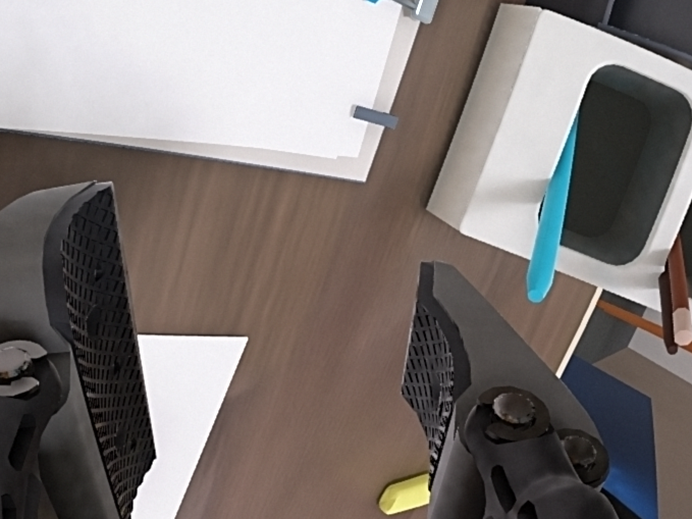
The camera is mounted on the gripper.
Check: the yellow highlighter near 417,490 nearer than 20 centimeters to camera?
no
Check: the light blue pencil near 542,248 nearer than 30 centimeters to camera?
yes
Check: point 529,13 nearer than 40 centimeters to camera?
yes
Check: point 674,131 nearer than 47 centimeters to camera?
yes
Check: point 2,376 nearer than 15 centimeters to camera?
yes
